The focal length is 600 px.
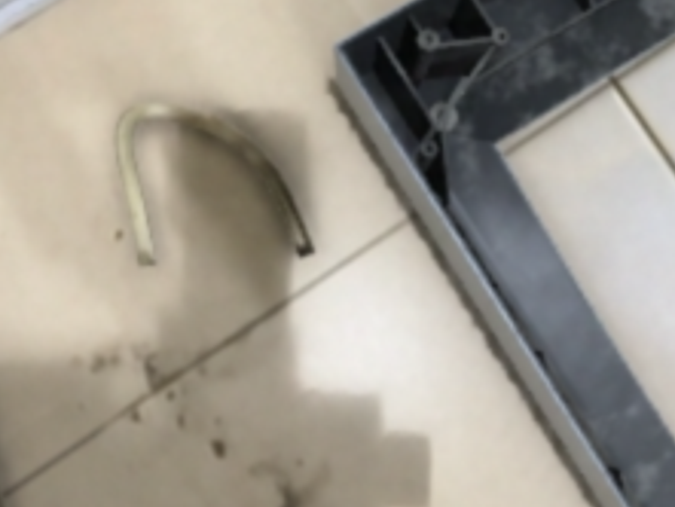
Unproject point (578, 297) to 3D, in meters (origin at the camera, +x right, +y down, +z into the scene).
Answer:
(0.100, 0.019, 0.241)

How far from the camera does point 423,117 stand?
0.224 meters

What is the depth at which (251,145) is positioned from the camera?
24.3 cm

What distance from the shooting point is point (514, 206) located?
242mm

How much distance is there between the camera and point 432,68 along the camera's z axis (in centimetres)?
24.1

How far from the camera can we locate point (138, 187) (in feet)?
0.790

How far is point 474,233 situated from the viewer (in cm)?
24.6

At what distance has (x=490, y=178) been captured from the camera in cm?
24.3

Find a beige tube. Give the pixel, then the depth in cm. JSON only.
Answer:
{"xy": [267, 166], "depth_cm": 24.2}

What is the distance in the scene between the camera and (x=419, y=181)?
20.6cm
